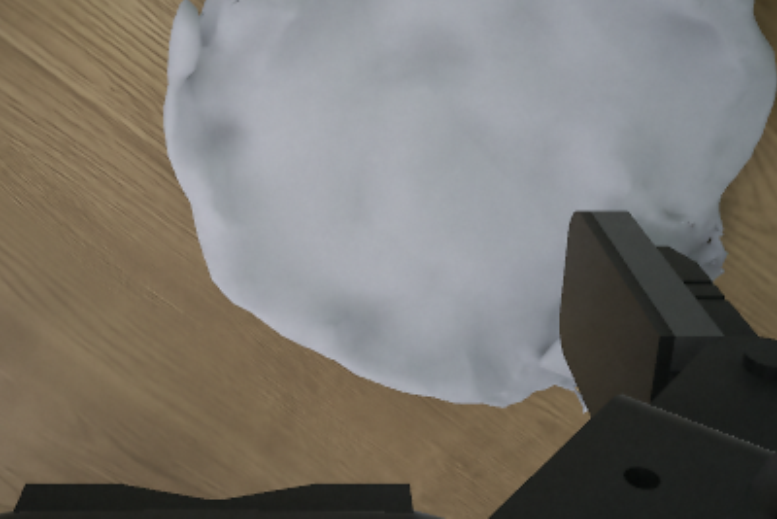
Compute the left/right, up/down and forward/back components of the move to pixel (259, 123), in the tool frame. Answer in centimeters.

Left 2.1 centimeters / down 8.0 centimeters / forward 32.5 centimeters.

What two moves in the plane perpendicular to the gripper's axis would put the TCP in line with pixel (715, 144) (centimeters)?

Right 20.5 centimeters / down 9.4 centimeters.

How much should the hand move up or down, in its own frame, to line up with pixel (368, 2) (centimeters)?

Down 2.2 centimeters.

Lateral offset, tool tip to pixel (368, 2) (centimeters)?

Right 3.0 centimeters.

